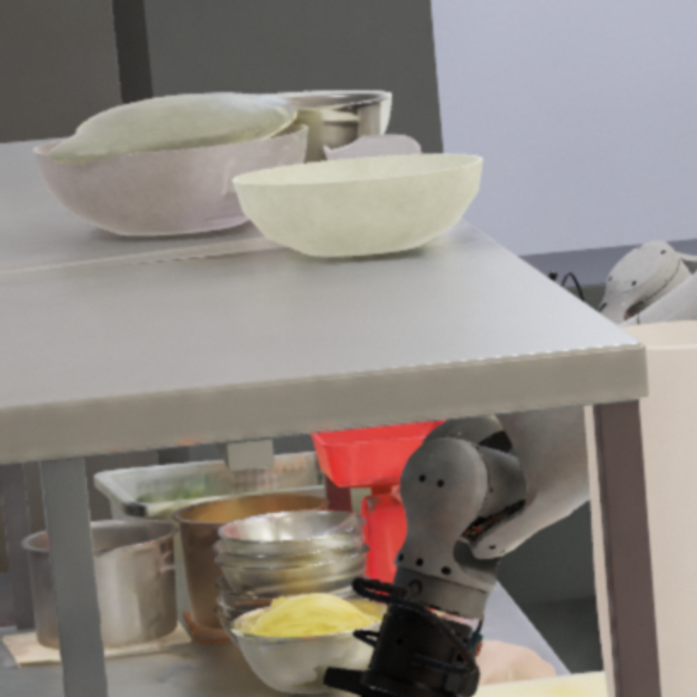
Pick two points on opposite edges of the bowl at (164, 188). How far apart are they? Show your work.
True size ≈ 22.6 cm
Opposite edges: (42, 178), (304, 151)
Apparent size = √((304 - 42)² + (178 - 151)²) = 263 px
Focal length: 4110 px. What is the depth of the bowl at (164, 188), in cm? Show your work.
Depth = focal length · true size / apparent size = 4110 · 22.6 / 263 = 353.2 cm
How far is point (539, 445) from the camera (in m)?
3.15
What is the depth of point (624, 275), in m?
4.05
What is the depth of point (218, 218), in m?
3.54
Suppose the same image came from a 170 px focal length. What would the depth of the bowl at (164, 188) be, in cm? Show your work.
Depth = focal length · true size / apparent size = 170 · 22.6 / 263 = 14.6 cm
